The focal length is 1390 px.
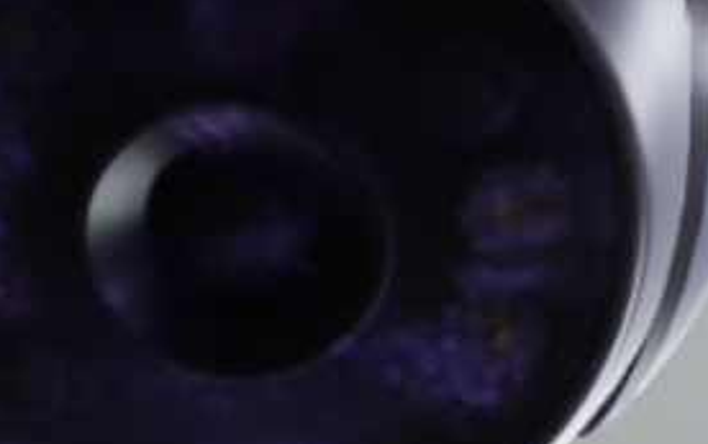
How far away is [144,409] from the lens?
0.122m

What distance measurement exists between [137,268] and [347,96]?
0.080ft

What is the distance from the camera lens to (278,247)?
4.61 inches

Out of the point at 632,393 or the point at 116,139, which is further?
the point at 632,393

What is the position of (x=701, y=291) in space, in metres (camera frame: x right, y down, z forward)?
(0.035, 0.007, 0.138)

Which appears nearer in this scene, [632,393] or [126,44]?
[126,44]

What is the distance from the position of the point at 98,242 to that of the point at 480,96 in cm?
3.4

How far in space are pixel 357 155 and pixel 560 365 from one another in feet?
0.086

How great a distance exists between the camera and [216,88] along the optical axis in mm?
109

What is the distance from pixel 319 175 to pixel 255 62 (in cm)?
1.2

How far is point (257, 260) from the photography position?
11.8 centimetres

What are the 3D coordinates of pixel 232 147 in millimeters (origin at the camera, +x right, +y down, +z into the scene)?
(-10, -6, 115)

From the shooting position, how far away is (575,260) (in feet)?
0.377

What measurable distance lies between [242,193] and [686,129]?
3.9 centimetres

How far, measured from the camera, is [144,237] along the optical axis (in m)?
0.119

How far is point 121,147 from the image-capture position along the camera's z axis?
11.1cm

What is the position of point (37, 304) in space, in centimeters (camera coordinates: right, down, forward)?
(-2.7, 0.7, 11.8)

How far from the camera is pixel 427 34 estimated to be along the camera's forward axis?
10.7cm

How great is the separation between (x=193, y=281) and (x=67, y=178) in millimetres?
14

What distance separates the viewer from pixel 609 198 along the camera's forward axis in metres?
0.112
